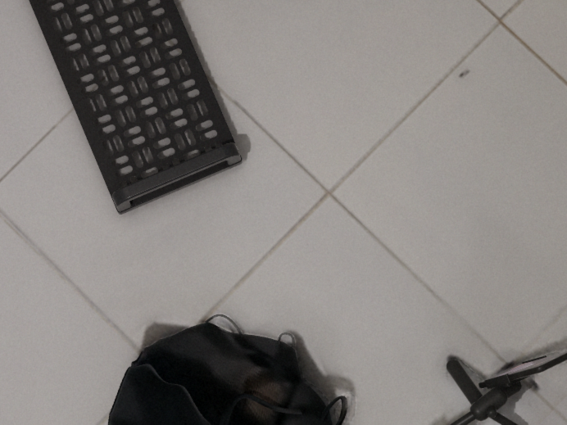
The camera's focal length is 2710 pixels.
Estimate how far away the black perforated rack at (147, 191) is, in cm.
446.2
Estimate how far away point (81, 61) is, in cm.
449.0
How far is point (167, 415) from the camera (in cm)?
420.3
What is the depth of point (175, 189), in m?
4.40
